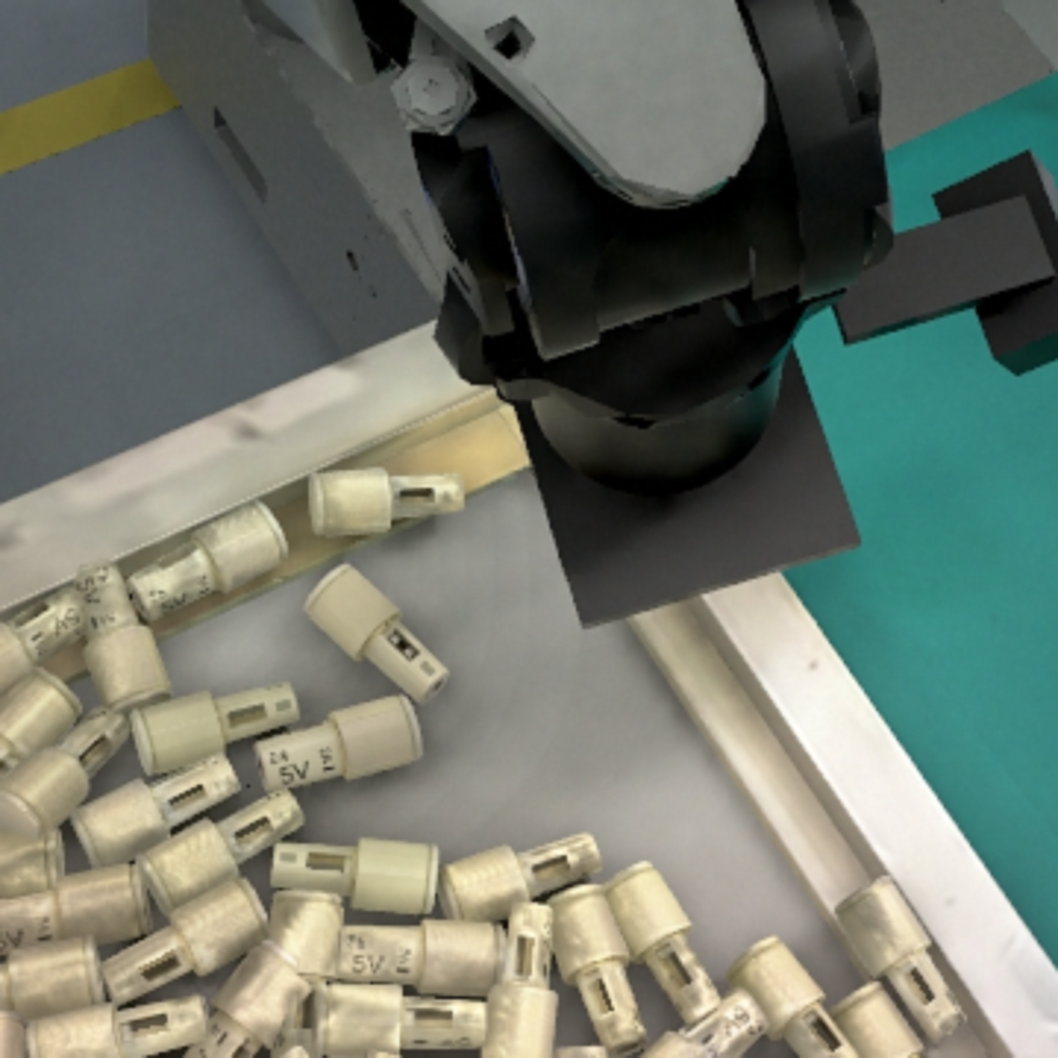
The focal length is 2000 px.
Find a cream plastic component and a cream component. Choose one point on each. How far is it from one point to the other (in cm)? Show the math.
Cream plastic component: at (307, 750), depth ≈ 55.8 cm
Cream component: at (186, 571), depth ≈ 57.1 cm
Gap across the image ≈ 6.1 cm
Depth gap = 57.1 - 55.8 = 1.3 cm
Straight-line distance = √(gap across the image² + depth gap²) = √(6.1² + 1.3²) = 6.2 cm
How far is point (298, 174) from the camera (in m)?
1.351
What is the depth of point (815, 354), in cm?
67.4
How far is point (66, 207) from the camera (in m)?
1.513
